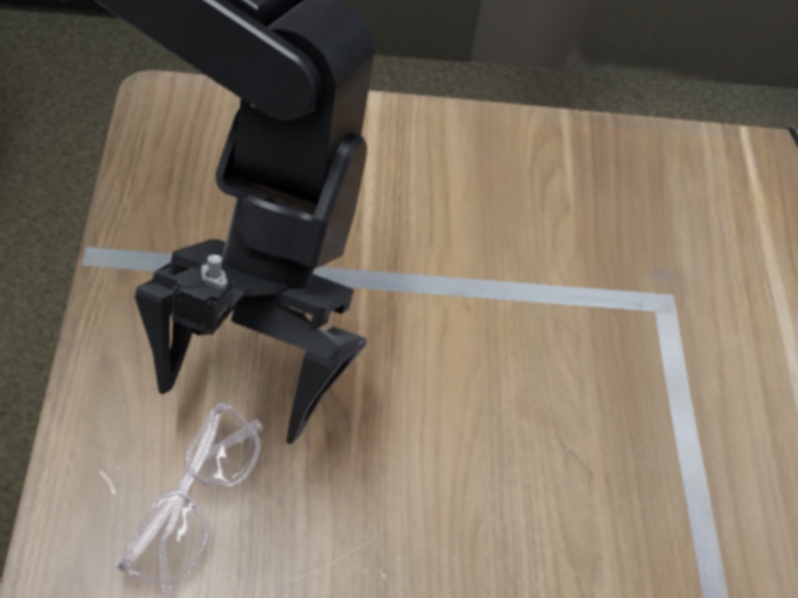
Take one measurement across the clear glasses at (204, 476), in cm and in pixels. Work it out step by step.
Physical size: about 12.9 cm
Opposite edges: (147, 580), (241, 413)
Size in pixels = sqrt((241 - 147)^2 + (580 - 413)^2) = 192 px
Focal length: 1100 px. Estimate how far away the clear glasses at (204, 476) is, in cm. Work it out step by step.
Distance = focal length * physical size / size in pixels = 1100 * 12.9 / 192 = 73.9 cm
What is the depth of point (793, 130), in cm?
102.2
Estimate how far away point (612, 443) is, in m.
0.805
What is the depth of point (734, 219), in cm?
95.3
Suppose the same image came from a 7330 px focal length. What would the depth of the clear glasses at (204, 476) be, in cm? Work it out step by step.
Distance = focal length * physical size / size in pixels = 7330 * 12.9 / 192 = 492.5 cm
